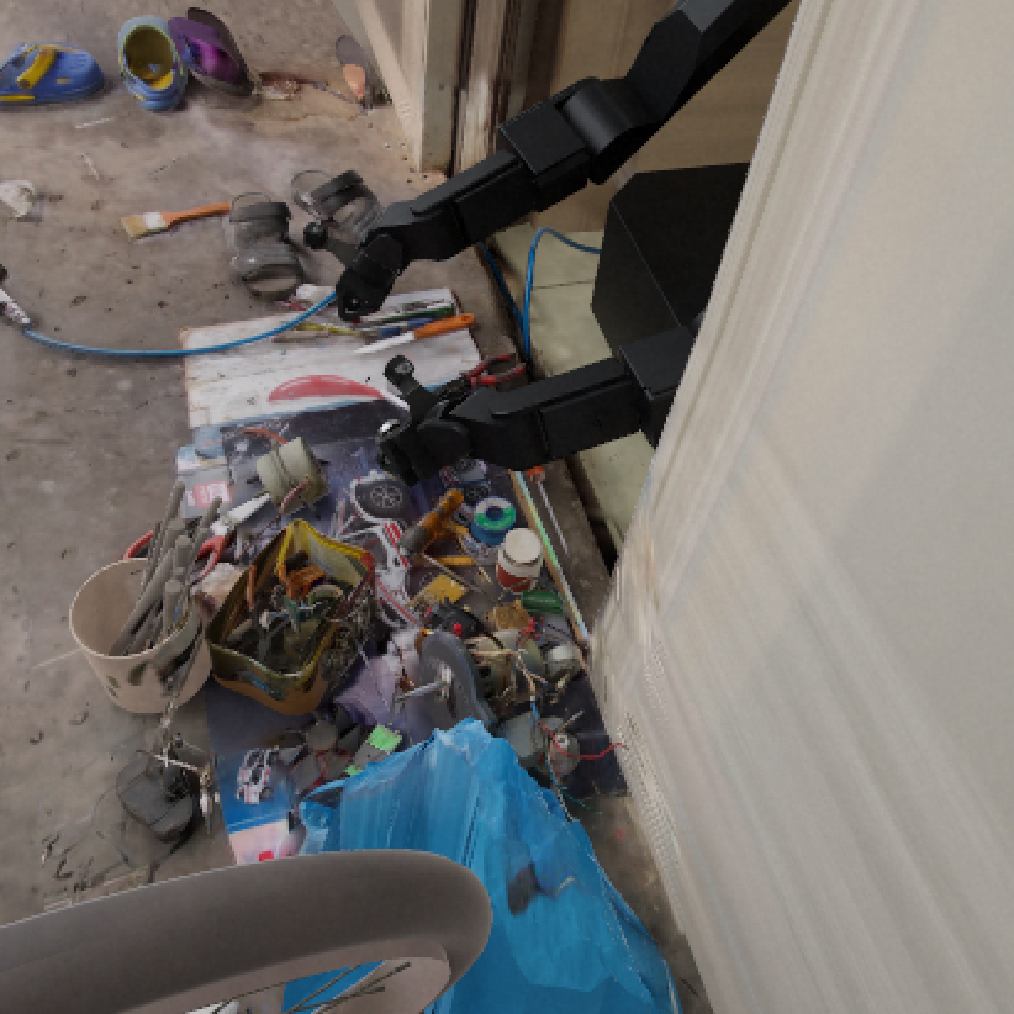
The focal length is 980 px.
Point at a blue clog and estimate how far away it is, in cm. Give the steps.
Position in the image: (53, 67)
Endpoints: (41, 42), (41, 106)
Size in pixels = 106 - 42 = 64 px
Real size ≈ 11.0 cm
Distance from the camera = focal length × real size / size in pixels = 980 × 11.0 / 64 = 168.4 cm
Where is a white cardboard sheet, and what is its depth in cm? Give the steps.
Position in the image: (329, 363)
Endpoints: (190, 414), (475, 347)
Size in pixels = √((475 - 190)² + (414 - 347)²) = 293 px
Real size ≈ 40.7 cm
Distance from the camera = focal length × real size / size in pixels = 980 × 40.7 / 293 = 136.1 cm
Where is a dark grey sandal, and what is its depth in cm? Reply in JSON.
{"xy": [284, 272], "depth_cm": 147.0}
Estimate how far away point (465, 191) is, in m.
1.232
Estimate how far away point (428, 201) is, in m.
1.235
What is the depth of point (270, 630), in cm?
106.2
